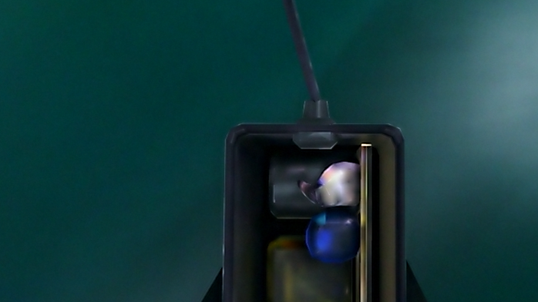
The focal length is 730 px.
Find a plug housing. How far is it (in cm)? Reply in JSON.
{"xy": [333, 256], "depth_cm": 11.1}
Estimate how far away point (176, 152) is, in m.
0.167
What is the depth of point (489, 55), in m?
0.169
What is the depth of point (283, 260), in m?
0.118
